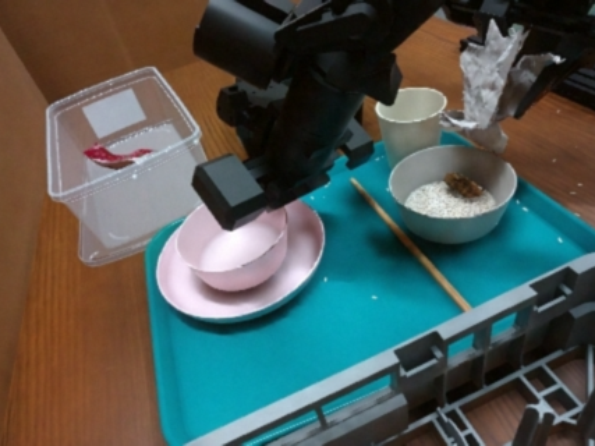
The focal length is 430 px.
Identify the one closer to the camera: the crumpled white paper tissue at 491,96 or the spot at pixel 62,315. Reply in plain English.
The crumpled white paper tissue at 491,96 is closer.

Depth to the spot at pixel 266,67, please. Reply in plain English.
That's 30.5 cm.

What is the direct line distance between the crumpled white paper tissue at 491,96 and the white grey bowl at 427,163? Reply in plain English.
I get 11.0 cm.

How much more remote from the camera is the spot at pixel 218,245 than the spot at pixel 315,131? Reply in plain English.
Roughly 15.8 cm.

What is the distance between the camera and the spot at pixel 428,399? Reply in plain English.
The spot at pixel 428,399 sits about 32.7 cm away.

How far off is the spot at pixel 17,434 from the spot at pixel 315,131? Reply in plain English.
About 37.4 cm.

